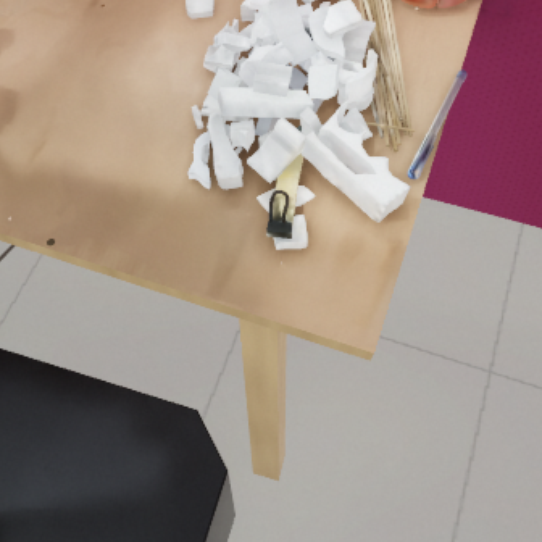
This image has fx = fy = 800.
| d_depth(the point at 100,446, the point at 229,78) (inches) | 10.5 |
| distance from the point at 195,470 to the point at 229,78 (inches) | 19.8 |
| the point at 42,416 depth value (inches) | 41.5 |
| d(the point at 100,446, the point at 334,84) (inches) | 22.3 |
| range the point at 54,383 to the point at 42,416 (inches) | 1.9 |
